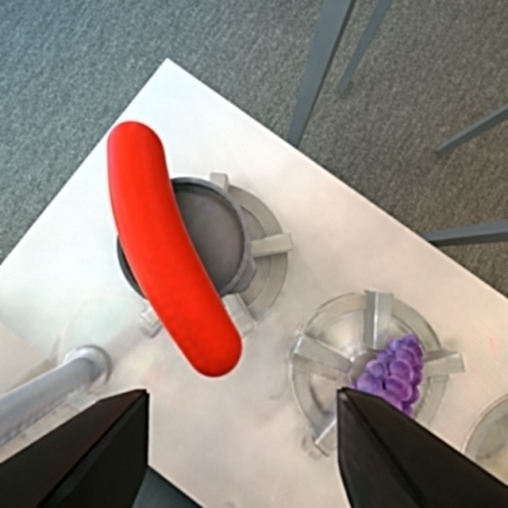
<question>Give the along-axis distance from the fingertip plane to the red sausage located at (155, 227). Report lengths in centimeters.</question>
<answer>1.4 cm</answer>
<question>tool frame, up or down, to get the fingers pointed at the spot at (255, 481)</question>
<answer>down</answer>
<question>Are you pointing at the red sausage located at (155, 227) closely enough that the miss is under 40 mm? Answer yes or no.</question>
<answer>no</answer>
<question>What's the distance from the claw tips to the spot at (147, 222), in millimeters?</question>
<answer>72 mm</answer>
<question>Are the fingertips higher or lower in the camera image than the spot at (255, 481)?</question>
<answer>higher</answer>
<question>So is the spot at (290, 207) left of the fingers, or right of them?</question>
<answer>right</answer>
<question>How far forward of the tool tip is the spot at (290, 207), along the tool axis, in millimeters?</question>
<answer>140 mm</answer>
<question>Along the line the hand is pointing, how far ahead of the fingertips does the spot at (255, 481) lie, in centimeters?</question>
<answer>13.5 cm</answer>
